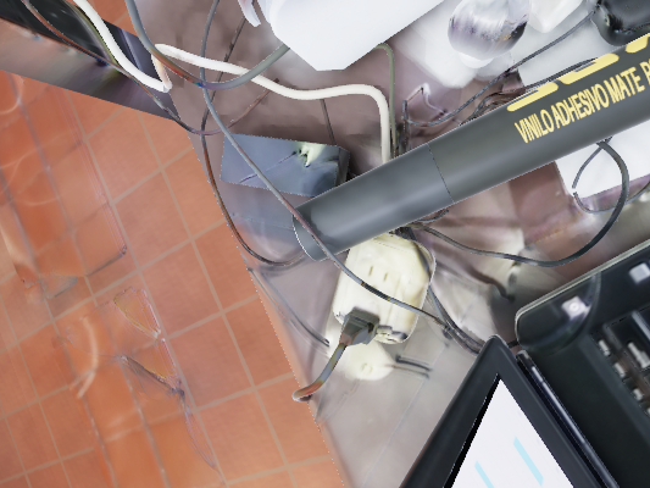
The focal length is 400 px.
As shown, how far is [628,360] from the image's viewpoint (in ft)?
0.872

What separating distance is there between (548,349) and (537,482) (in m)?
0.088

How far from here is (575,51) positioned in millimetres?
288

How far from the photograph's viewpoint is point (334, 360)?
287 mm

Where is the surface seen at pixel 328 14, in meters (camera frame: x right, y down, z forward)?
(0.003, -0.153, 0.267)

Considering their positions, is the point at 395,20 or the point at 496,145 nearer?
the point at 496,145

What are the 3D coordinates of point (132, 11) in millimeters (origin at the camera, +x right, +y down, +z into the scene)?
(-144, -174, 300)

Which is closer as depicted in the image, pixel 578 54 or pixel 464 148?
pixel 464 148

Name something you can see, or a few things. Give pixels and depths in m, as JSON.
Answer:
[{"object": "dark grey power plug", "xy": [357, 330], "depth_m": 0.298}, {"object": "black tube", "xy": [553, 112], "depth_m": 0.247}]

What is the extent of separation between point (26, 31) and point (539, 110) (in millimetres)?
436

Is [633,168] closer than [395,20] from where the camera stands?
Yes

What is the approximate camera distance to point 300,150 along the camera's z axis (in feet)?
1.122

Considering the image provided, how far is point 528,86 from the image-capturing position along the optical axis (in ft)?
0.979

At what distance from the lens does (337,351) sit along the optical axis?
28.9cm

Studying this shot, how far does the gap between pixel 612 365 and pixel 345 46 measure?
298mm

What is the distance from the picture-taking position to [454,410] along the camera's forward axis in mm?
215

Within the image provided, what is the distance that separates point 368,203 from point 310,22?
127 millimetres

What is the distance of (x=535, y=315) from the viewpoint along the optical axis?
11.19 inches
